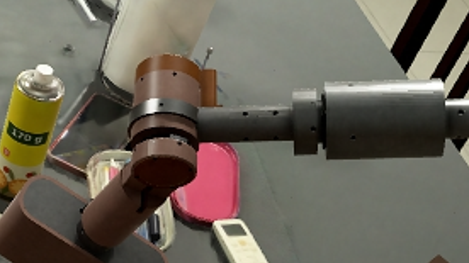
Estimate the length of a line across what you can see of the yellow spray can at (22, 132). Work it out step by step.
Real span ≈ 5.7 cm
Edge pixels: (3, 128), (50, 139)
Apparent span = √((50 - 3)² + (139 - 128)²) = 48 px
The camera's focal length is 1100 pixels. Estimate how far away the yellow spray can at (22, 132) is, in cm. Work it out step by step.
Distance from the camera = focal length · real span / apparent span = 1100 · 5.7 / 48 = 130.6 cm
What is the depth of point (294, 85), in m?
1.740
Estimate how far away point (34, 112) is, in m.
1.261
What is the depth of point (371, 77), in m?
1.828
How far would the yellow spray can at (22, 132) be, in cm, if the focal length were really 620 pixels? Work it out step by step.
Distance from the camera = focal length · real span / apparent span = 620 · 5.7 / 48 = 73.6 cm
